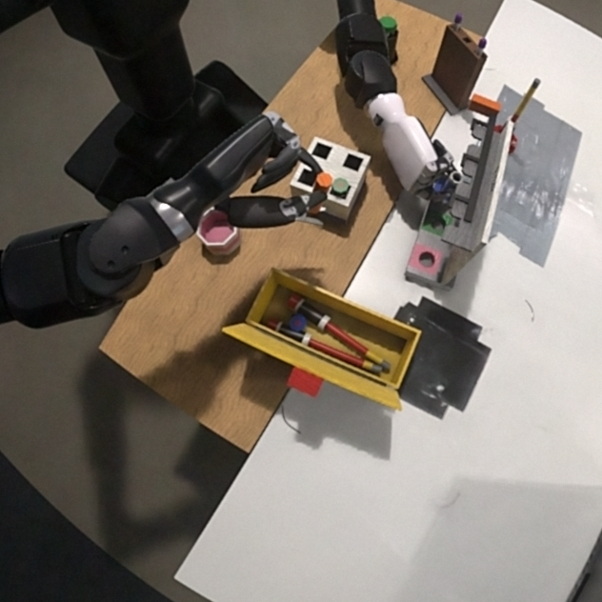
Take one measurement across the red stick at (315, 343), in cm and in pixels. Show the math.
Physical size ≈ 17.0 cm
Endpoints: (267, 322), (380, 372)
Size in the image = sqrt((380 - 267)^2 + (372 - 322)^2) = 124 px
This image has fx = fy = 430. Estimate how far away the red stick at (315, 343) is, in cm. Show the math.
Depth = focal length * physical size / size in the image = 430 * 17.0 / 124 = 59.0 cm
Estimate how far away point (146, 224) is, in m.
0.34
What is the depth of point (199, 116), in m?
0.87
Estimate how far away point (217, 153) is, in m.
0.37
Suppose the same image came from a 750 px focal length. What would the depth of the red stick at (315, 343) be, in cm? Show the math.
Depth = focal length * physical size / size in the image = 750 * 17.0 / 124 = 102.8 cm
